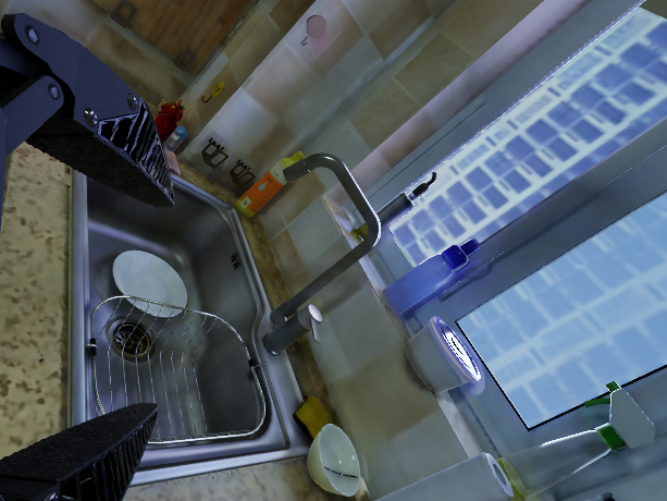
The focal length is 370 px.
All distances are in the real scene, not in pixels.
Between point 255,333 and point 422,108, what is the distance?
25.95 inches

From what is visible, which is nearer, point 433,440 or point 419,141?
point 433,440

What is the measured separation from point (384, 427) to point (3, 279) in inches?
25.78

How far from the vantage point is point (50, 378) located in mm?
388

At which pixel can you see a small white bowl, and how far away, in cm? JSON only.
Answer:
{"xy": [330, 449], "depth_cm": 67.3}

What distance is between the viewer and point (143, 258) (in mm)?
881

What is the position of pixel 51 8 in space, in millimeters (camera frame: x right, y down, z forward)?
(-656, -561, 841)

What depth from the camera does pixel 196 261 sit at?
1.001m

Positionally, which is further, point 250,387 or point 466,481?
point 250,387

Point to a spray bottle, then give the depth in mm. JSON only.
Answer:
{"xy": [560, 455], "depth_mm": 574}

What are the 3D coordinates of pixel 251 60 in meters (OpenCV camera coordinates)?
(-0.203, -0.463, 0.918)

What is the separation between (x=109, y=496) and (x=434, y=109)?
0.981 metres

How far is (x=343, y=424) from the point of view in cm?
76.0

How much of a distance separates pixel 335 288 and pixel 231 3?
30.59 inches

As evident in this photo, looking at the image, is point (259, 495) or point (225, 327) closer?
point (259, 495)

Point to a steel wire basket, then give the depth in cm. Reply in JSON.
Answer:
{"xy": [95, 388], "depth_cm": 42.9}

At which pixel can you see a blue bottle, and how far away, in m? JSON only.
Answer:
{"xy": [416, 278], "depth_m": 0.794}

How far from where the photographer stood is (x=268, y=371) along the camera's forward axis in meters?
0.704

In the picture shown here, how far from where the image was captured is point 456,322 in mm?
795

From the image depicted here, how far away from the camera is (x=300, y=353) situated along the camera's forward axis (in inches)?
33.41

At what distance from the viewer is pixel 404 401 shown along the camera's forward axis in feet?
2.330
